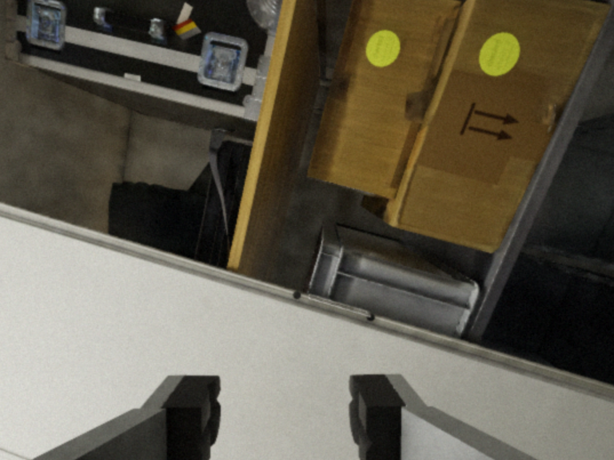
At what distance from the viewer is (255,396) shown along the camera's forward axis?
0.540m

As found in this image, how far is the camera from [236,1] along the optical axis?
0.561 m

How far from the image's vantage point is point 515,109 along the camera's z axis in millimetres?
485

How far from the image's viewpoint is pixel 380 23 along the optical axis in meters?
0.520

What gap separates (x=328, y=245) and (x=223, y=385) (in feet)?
1.224

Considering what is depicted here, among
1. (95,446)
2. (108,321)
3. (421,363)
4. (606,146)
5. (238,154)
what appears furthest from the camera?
(606,146)

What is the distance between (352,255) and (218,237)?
382 millimetres

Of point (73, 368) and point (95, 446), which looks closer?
point (95, 446)

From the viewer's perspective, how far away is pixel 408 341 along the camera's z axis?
501 mm

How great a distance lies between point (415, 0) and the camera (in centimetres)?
51.1

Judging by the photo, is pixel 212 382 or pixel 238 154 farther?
pixel 238 154

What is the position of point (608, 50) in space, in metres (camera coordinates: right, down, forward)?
(0.467, -0.278, 0.460)

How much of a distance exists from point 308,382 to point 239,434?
207 mm

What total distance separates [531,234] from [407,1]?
37.46 inches

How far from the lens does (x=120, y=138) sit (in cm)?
109.3

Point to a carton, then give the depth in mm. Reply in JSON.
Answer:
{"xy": [387, 104], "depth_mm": 538}

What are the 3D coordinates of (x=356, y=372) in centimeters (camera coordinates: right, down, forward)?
(9.4, 28.3, 51.7)

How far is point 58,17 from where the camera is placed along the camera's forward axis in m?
0.597
